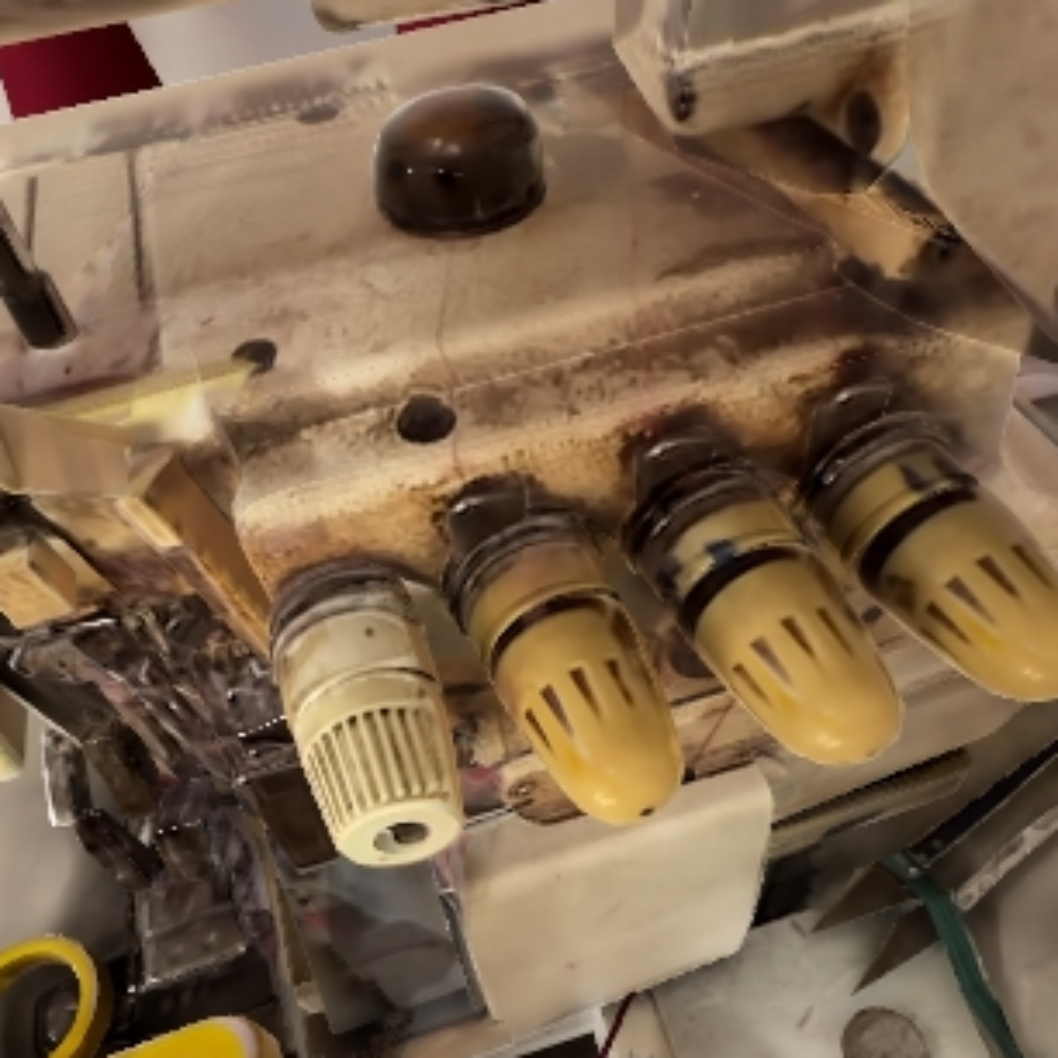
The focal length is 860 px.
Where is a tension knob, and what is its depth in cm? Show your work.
Location: (354, 748)
Endpoints: (342, 615), (404, 864)
Apparent size = √((404 - 342)² + (864 - 615)²) = 257 px
Actual size ≈ 3.2 cm
Distance from the camera = focal length × actual size / apparent size = 860 × 3.2 / 257 = 10.7 cm
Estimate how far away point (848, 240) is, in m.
0.117
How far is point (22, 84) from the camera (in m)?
0.267
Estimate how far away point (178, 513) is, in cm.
10.3
